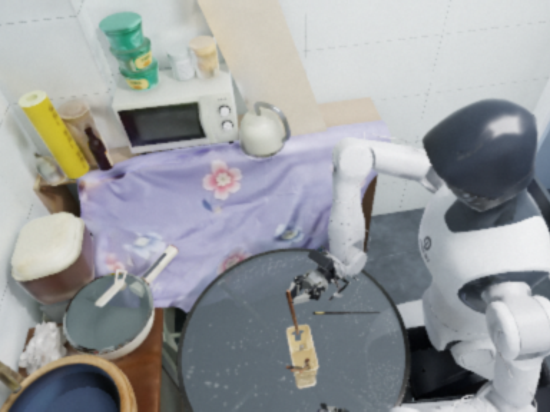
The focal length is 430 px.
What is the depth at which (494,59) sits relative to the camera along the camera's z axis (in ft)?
6.509

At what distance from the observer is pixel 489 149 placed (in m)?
0.765

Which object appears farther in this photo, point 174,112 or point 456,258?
point 174,112

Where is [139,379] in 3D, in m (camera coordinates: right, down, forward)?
(-0.451, 0.581, 1.431)

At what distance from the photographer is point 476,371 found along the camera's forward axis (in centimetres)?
144.8

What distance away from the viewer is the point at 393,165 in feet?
3.853

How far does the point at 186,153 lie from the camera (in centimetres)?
182.7

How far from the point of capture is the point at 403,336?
4.795 feet

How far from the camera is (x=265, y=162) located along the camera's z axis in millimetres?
1813

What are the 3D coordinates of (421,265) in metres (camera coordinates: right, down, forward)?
(0.861, 0.348, 2.476)

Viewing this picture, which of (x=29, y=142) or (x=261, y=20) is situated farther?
(x=29, y=142)

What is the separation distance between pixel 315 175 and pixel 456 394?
113.7 cm

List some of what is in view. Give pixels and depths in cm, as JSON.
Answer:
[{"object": "small cylindrical container", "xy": [204, 50], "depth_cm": 160.5}, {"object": "yellow cylinder", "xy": [42, 115], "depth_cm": 154.0}, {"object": "microwave oven", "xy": [186, 119], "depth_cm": 170.9}, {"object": "lidded container", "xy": [47, 266], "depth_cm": 143.1}]

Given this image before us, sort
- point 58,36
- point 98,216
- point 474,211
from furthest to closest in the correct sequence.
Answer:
point 98,216 > point 58,36 > point 474,211

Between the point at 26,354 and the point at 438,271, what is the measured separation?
1352 millimetres

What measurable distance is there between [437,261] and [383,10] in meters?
1.173

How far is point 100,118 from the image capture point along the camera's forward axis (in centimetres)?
178.4

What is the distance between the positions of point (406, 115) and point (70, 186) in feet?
5.528
